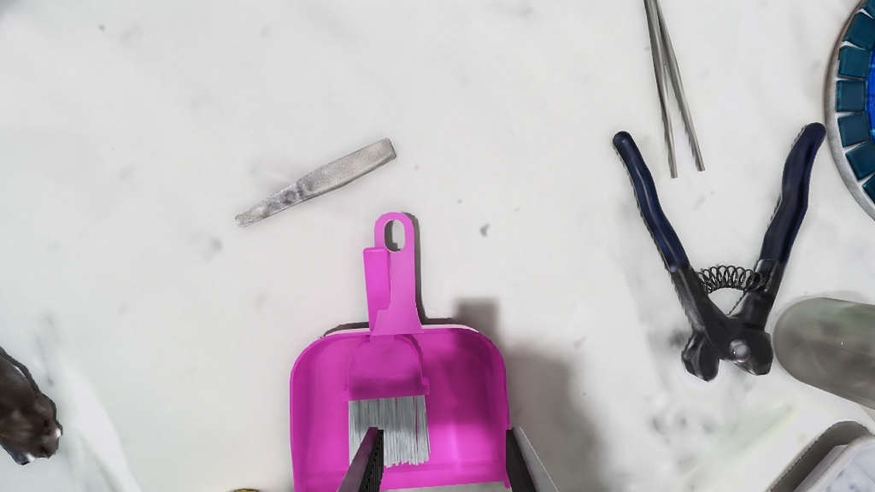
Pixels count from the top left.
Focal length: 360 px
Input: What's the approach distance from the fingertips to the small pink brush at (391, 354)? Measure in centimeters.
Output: Only counting the approach direction, the small pink brush at (391, 354) is forward of the fingertip plane by 3.1 cm.
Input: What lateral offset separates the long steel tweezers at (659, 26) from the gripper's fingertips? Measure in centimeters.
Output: The left/right displacement of the long steel tweezers at (659, 26) relative to the tool tip is 13.5 cm to the right.
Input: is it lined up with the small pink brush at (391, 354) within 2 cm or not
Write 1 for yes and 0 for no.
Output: 0
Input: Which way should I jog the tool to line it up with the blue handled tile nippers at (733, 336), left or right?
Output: Horizontally, the blue handled tile nippers at (733, 336) is offset from the gripper to the right.
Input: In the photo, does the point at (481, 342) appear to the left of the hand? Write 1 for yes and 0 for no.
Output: 0
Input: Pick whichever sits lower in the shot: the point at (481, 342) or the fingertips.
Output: In the shot, the fingertips appear lower than the point at (481, 342).
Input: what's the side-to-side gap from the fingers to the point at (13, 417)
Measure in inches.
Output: The off-center distance of the point at (13, 417) from the gripper centerline is 9.5 in to the left.
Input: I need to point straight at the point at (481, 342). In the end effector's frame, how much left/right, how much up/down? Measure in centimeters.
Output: Aligning the claw with the point at (481, 342) in the gripper's frame takes 2.4 cm to the right and 3.7 cm up.
